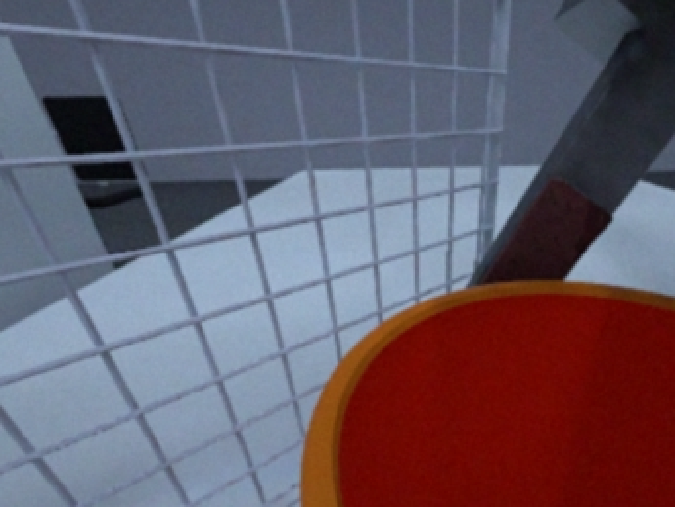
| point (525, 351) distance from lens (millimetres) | 65 |
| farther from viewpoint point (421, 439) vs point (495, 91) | point (495, 91) |
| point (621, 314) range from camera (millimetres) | 55 |
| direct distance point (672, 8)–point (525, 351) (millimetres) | 65 |
